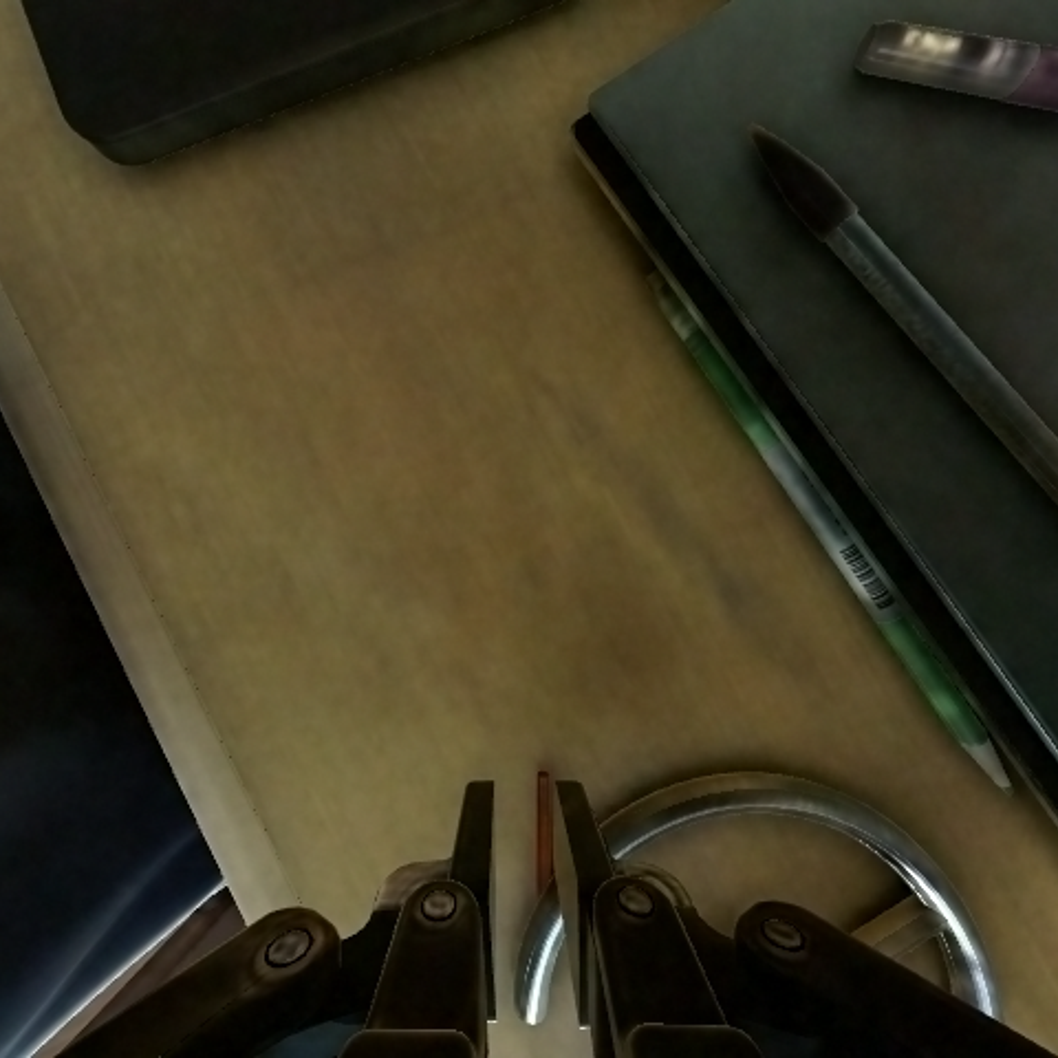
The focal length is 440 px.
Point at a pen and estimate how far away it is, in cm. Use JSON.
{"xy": [838, 214], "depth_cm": 11.0}
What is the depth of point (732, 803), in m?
0.12
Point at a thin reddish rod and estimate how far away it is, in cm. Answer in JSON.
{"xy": [541, 794], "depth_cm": 12.8}
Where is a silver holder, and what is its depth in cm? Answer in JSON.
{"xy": [715, 792], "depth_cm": 12.3}
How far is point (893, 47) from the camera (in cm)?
11.1
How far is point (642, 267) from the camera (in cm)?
13.9
